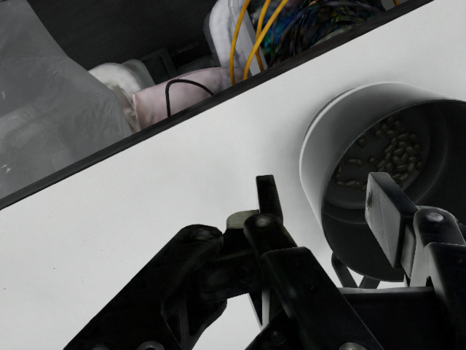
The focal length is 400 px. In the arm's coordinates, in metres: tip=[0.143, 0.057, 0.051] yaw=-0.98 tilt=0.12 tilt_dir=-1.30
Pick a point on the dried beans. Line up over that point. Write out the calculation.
Dried beans: at (413, 158)
Where the gripper would land: (261, 103)
Error right in the picture ≈ 0.122 m
Error up in the picture ≈ -0.049 m
Picture right, in the arm's axes = (cos(yaw), sin(yaw)) = (cos(-0.98), sin(-0.98)) = (0.557, -0.830)
Picture up, in the arm's axes = (-sin(yaw), cos(yaw)) = (0.830, 0.557)
Move = error right × picture right + error up × picture up = 0.122 × (0.557, -0.830) + (-0.049) × (0.830, 0.557) = (0.027, -0.129) m
Target = tip + move = (0.143, 0.057) + (0.027, -0.129) = (0.170, -0.072) m
Distance to move = √(0.027² + (-0.129)²) = 0.132 m
Lined up already (within 0.02 m)? 0.132 ≥ 0.02, so no
